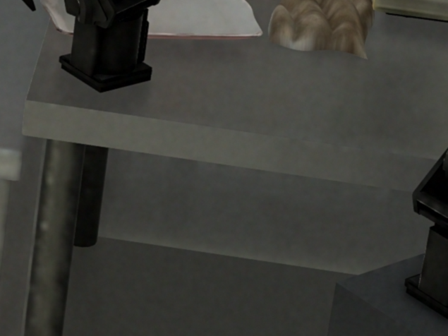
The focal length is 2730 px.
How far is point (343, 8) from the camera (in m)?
2.696
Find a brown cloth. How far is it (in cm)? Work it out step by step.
Pixel: (305, 7)
Opposite edges: (274, 9), (372, 25)
Size in the image = √((372 - 274)² + (25 - 9)²) = 99 px
Actual size ≈ 10.3 cm
Depth = focal length × actual size / size in the image = 2730 × 10.3 / 99 = 284.0 cm
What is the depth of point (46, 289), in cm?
260.6
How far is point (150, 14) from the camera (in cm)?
268.0
